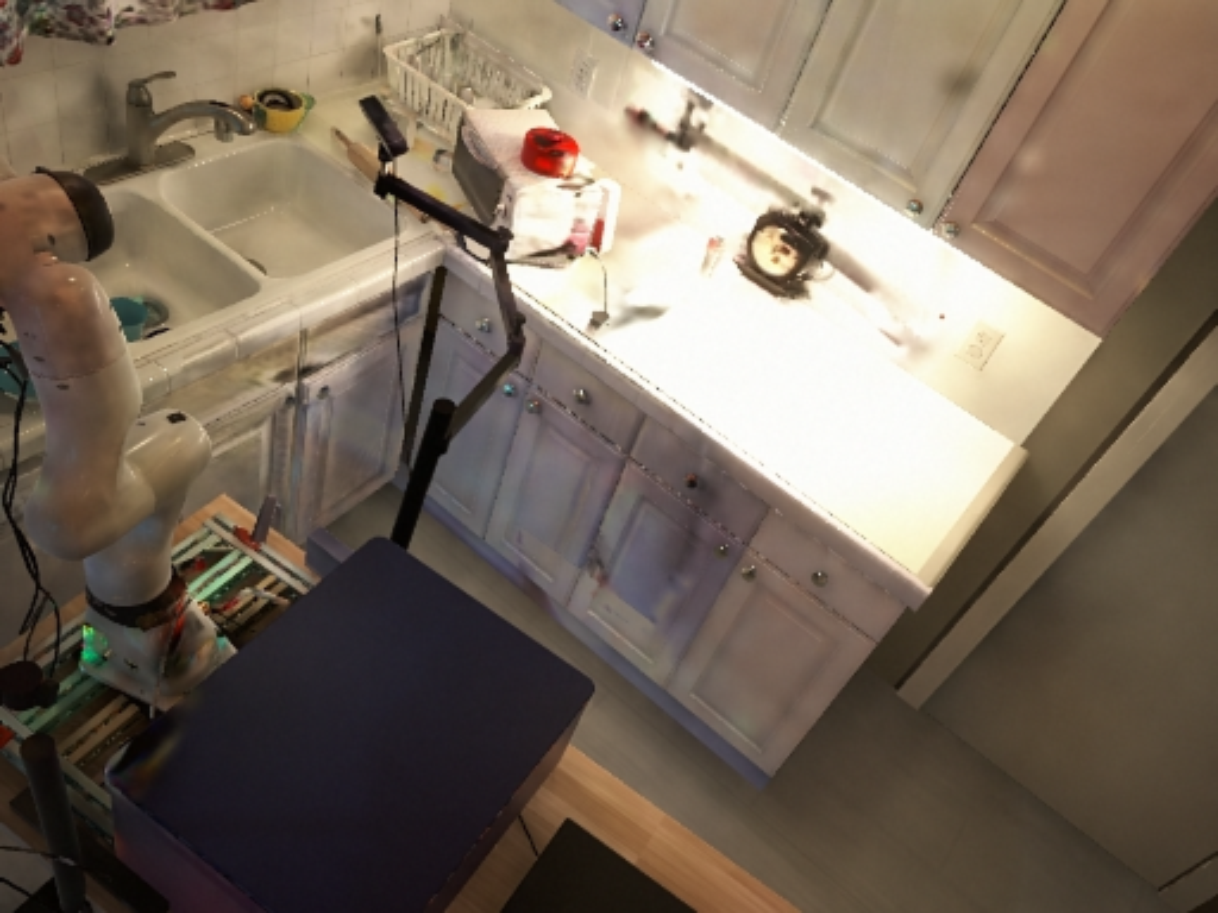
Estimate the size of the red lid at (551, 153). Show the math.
True size ≈ 12.8 cm
Edge pixels: (521, 147), (577, 158)
Size in the image = sqrt((577 - 521)^2 + (158 - 147)^2) = 57 px
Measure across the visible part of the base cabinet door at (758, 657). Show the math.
True size ≈ 34.1 cm
Edge pixels: (706, 616), (825, 710)
Size in the image = sqrt((825 - 706)^2 + (710 - 616)^2) = 152 px
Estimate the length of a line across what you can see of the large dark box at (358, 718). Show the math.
True size ≈ 50.3 cm
Edge pixels: (231, 879), (462, 589)
Size in the image = sqrt((462 - 231)^2 + (879 - 589)^2) = 371 px
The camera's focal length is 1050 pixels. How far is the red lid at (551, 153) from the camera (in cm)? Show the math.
Distance = focal length * true size / size in the image = 1050 * 12.8 / 57 = 235.8 cm
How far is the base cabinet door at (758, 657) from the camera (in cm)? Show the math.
Distance = focal length * true size / size in the image = 1050 * 34.1 / 152 = 235.6 cm
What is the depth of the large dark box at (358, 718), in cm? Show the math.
Distance = focal length * true size / size in the image = 1050 * 50.3 / 371 = 142.4 cm
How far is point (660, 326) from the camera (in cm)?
242.7
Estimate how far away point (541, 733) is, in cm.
144.7
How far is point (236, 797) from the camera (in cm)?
128.0
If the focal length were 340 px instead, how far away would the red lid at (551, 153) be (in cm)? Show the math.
Distance = focal length * true size / size in the image = 340 * 12.8 / 57 = 76.4 cm
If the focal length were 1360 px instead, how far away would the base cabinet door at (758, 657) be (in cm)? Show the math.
Distance = focal length * true size / size in the image = 1360 * 34.1 / 152 = 305.1 cm
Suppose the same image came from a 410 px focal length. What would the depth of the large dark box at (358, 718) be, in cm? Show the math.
Distance = focal length * true size / size in the image = 410 * 50.3 / 371 = 55.6 cm
